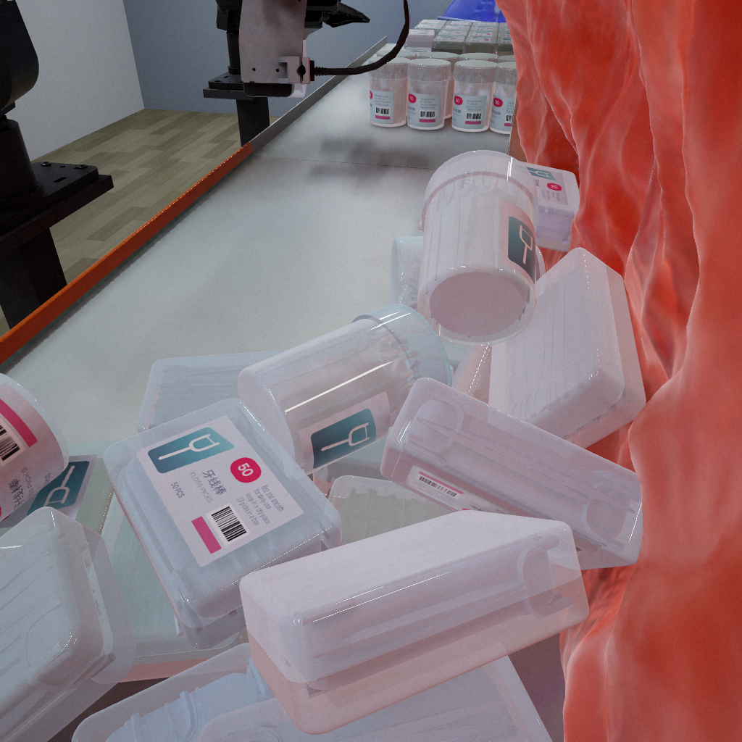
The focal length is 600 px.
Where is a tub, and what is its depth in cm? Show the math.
Location: (432, 67)
Opposite edges: (408, 70), (450, 70)
Span in pixels = 450 − 408 = 42 px
True span ≈ 5.2 cm
Distance = focal length × true span / span in pixels = 600 × 5.2 / 42 = 74.3 cm
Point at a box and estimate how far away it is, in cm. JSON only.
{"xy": [360, 664], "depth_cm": 12.9}
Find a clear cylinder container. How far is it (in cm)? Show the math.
Location: (341, 414)
Opposite edges: (305, 342), (358, 450)
Span in pixels = √((358 − 305)² + (450 − 342)²) = 120 px
True span ≈ 4.8 cm
Distance = focal length × true span / span in pixels = 600 × 4.8 / 120 = 24.0 cm
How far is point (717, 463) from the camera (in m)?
0.082
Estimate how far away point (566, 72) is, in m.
0.282
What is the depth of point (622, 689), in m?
0.114
